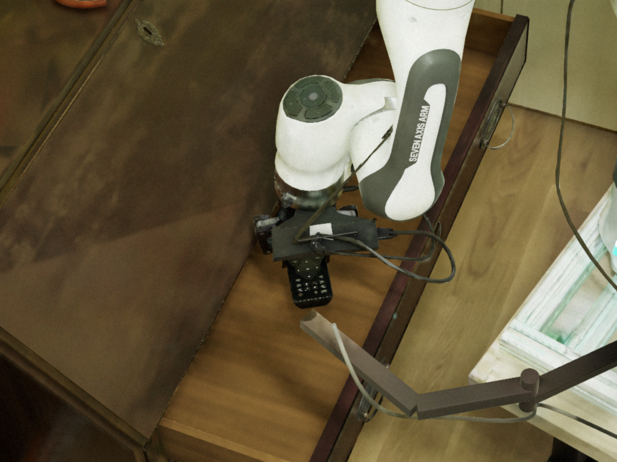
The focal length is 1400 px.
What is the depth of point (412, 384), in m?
2.762
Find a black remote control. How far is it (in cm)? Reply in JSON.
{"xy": [305, 283], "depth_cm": 189.3}
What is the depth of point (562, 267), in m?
1.906
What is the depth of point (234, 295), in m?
2.077
